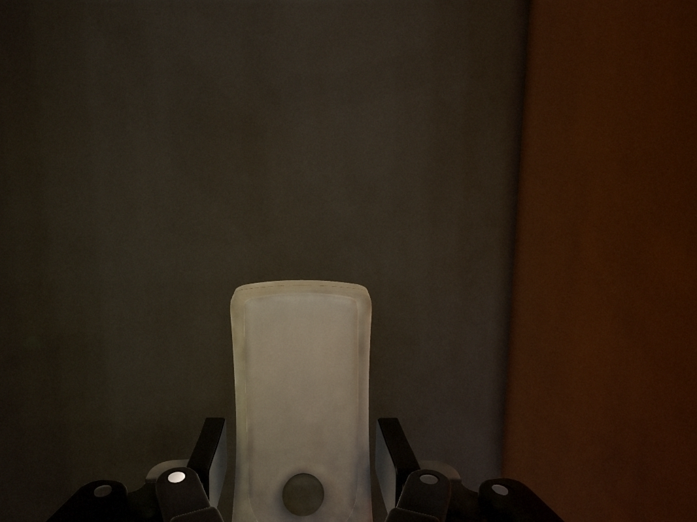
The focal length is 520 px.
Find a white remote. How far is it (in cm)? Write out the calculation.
Pixel: (327, 440)
Edges: (235, 401), (368, 400)
Size in the image = sqrt((368 - 235)^2 + (401 - 400)^2) = 133 px
Physical size ≈ 4.4 cm
Distance from the camera = focal length * physical size / size in the image = 520 * 4.4 / 133 = 17.2 cm
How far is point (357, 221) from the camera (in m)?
0.283
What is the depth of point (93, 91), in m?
0.268
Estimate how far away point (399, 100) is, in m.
0.273
